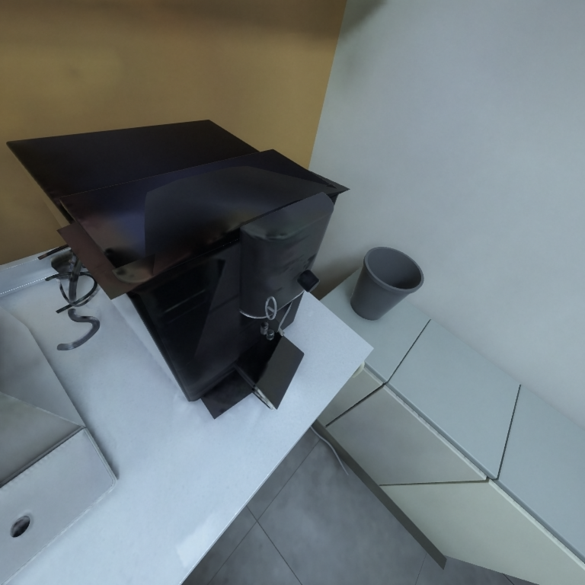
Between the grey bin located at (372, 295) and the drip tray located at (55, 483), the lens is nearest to the drip tray.
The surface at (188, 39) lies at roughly 46.5 cm from the camera.
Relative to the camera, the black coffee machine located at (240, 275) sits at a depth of 27.2 cm.
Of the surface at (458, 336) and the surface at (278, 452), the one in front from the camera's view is the surface at (278, 452).
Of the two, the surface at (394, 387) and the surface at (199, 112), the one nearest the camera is the surface at (199, 112).
